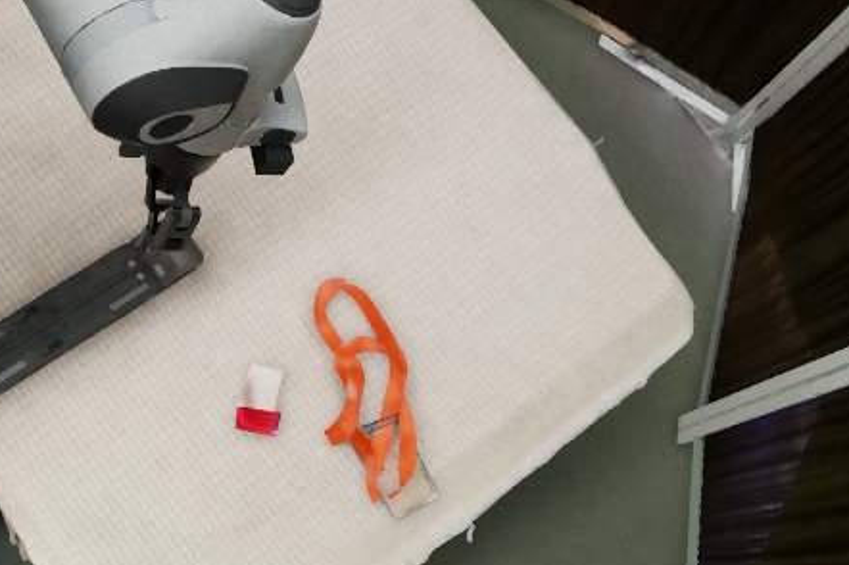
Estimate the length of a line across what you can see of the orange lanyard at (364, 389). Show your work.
True size ≈ 23.0 cm
Edge pixels: (351, 284), (379, 501)
Size in pixels = √((379 - 351)² + (501 - 284)²) = 219 px
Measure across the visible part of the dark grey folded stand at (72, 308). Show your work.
True size ≈ 6.4 cm
Edge pixels: (57, 284), (91, 338)
Size in pixels = √((91 - 57)² + (338 - 284)²) = 64 px
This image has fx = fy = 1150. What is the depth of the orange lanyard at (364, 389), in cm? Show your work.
Depth = focal length · true size / size in pixels = 1150 · 23.0 / 219 = 120.8 cm
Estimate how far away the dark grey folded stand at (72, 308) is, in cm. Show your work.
Depth = focal length · true size / size in pixels = 1150 · 6.4 / 64 = 115.0 cm
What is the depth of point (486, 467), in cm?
120.9
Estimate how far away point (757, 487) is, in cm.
167.7
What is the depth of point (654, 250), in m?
1.271
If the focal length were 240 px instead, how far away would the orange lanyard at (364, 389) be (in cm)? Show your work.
Depth = focal length · true size / size in pixels = 240 · 23.0 / 219 = 25.2 cm
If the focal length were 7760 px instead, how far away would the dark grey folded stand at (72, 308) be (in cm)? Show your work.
Depth = focal length · true size / size in pixels = 7760 · 6.4 / 64 = 776.0 cm
